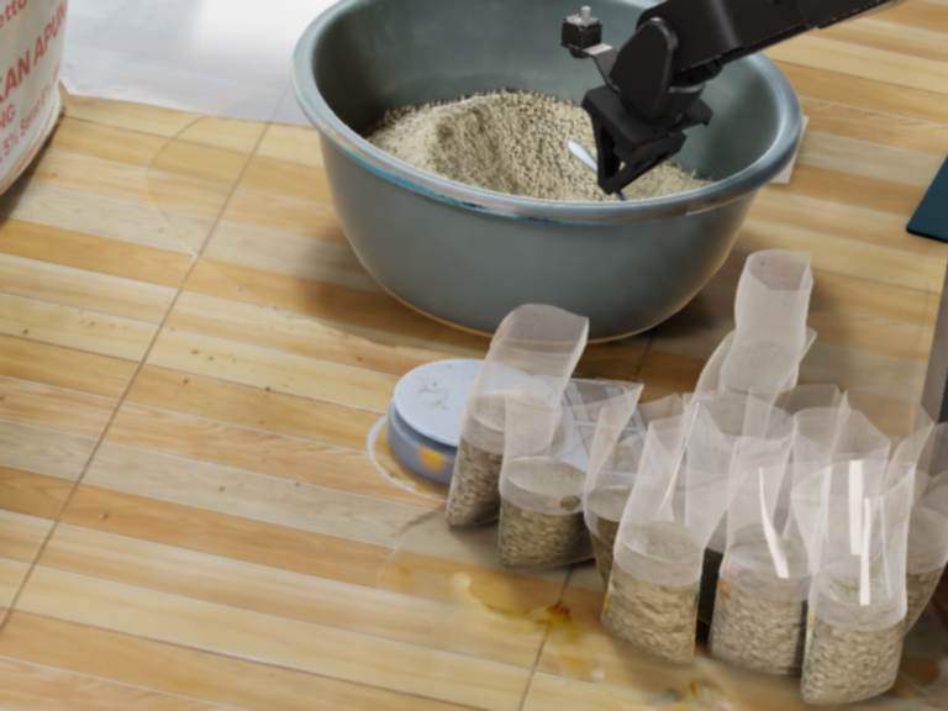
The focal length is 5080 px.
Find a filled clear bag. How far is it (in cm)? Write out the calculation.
Location: (852, 654)
Opposite edges: (852, 463), (852, 702)
Apparent size = 702 − 463 = 239 px
Physical size ≈ 18.1 cm
Depth = focal length × physical size / apparent size = 5080 × 18.1 / 239 = 384.7 cm
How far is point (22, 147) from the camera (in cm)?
431.8
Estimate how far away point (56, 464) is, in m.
3.988
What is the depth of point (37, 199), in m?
4.356
